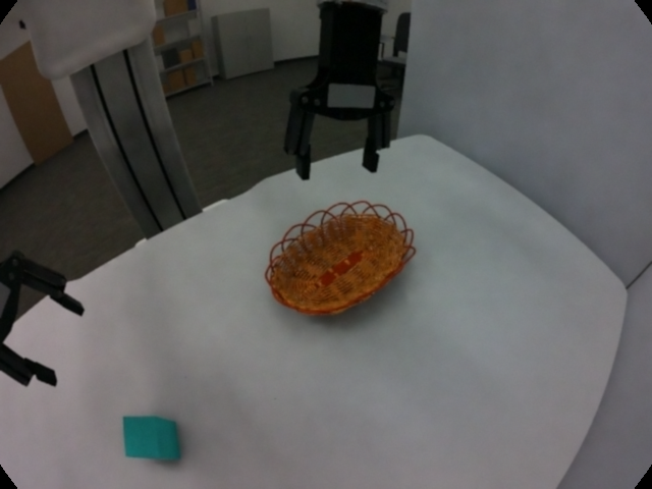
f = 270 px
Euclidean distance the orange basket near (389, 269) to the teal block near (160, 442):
29.2 centimetres
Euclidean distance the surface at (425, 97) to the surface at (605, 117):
41.6 centimetres
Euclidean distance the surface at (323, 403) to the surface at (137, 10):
55.2 centimetres
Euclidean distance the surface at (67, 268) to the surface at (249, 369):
191.0 centimetres
